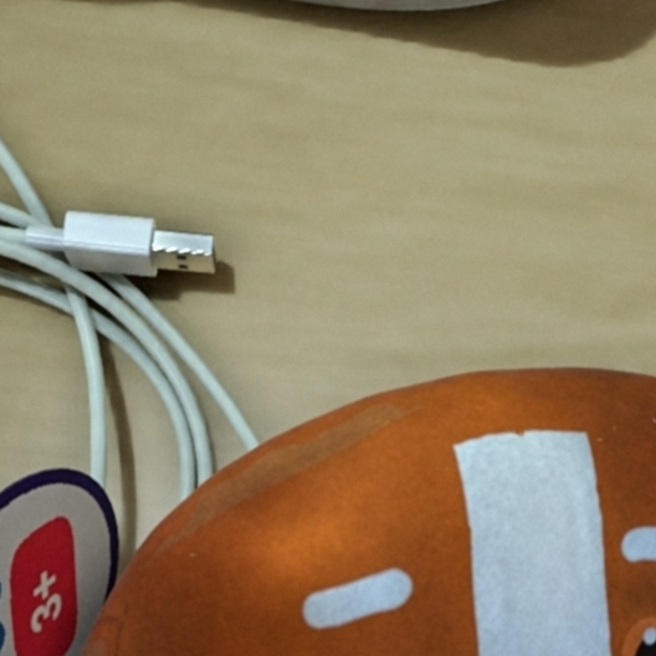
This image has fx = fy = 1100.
the point at x=528, y=261 depth (from camera) - 8.6 in
est. distance the white charging cable at x=114, y=246 to the point at x=292, y=368 - 1.7 in
distance from camera to the white charging cable at x=114, y=246 - 8.1 in
distance from the point at x=66, y=239 to the point at x=205, y=435 - 1.9 in
estimated 3D distance, the point at x=528, y=261 to the point at x=534, y=610 - 3.9 in
farther object (the point at x=534, y=610 | the point at x=292, y=368) - The point at x=292, y=368
the point at x=42, y=67 → the point at x=242, y=216 length - 1.9 in
